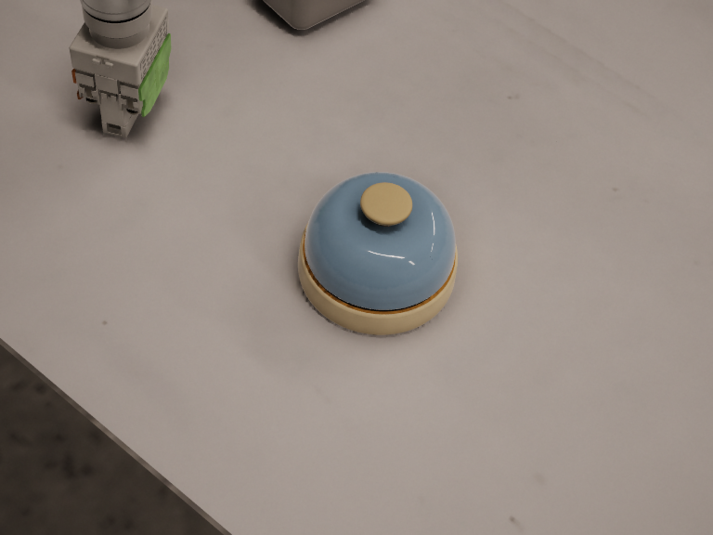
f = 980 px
**Question:** How far is the push button switch at (109, 72) from where the picture was taken (centimeters)? Tell me briefly.
**Answer:** Close to 37.9 cm.

**Question:** Compare point (437, 528) with point (673, 206): which one is closer to the camera? Tell me briefly.
**Answer:** Point (437, 528), by the look of it.

**Question:** What's the camera's distance to point (95, 499) (centimeters)? Answer in a sentence.
**Answer:** That's 22.3 cm.

**Question:** How much farther from the camera is point (110, 180) than point (620, 500) (centimeters)? Answer in a sentence.
**Answer:** My estimate is 6.4 cm.

**Question:** Estimate the camera's range to the blue bell at (359, 227). I need it in centimeters. Tell me briefly.
**Answer:** Maybe 35.1 cm.

**Question:** Checking: how far is point (389, 392) from my camera right now (centimeters)? Tell me briefly.
**Answer:** Approximately 35.4 cm.

**Question:** I want to know how far point (119, 165) is from the camera. I need it in centimeters. Tell me briefly.
**Answer:** Looks like 40.5 cm.

**Question:** Determine the distance from the blue bell at (359, 227) to the push button switch at (109, 72). I need it in centimeters. Tell me briefly.
**Answer:** approx 11.8 cm

